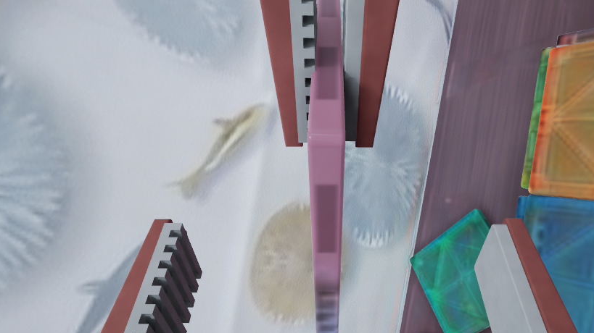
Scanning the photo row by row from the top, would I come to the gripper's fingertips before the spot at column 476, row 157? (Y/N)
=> N.
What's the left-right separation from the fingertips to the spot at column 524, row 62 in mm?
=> Right: 138 millimeters.
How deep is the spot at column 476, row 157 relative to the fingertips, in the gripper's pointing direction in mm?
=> About 181 millimeters.
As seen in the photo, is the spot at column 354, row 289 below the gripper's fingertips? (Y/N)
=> Y.
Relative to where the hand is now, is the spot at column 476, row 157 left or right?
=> Right.
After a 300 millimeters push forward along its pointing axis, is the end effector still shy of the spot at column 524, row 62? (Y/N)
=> N.
